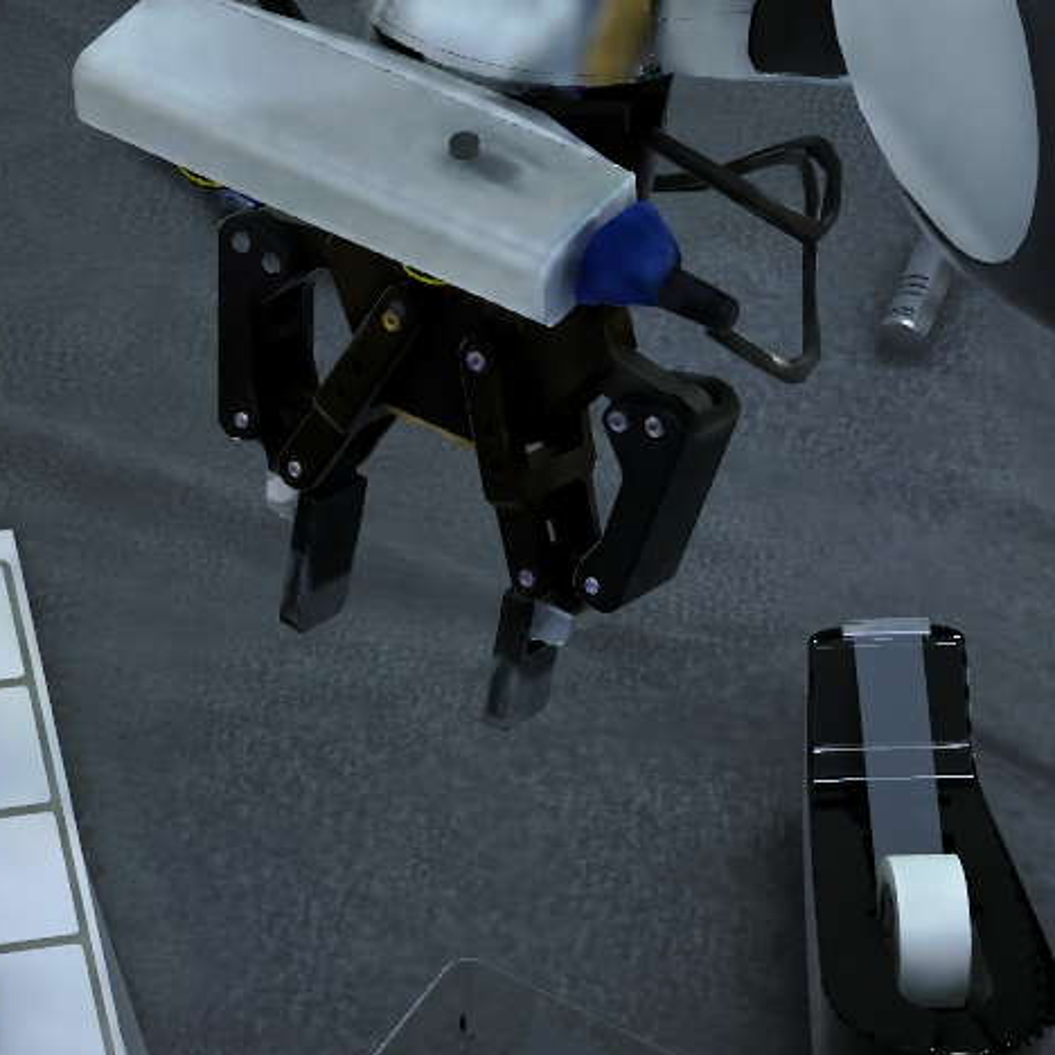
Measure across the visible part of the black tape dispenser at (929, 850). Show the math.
Actual size ≈ 5.8 cm
Edges: (802, 855), (1007, 848)
Apparent size = sqrt((1007 - 802)^2 + (855 - 848)^2) = 205 px
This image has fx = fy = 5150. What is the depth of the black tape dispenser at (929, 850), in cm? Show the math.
Distance from the camera = focal length * actual size / apparent size = 5150 * 5.8 / 205 = 145.7 cm
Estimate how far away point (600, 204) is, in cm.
112.9
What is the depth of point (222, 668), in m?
1.528
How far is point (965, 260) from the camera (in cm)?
71.9
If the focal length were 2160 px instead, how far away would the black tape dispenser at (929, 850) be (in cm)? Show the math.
Distance from the camera = focal length * actual size / apparent size = 2160 * 5.8 / 205 = 61.1 cm
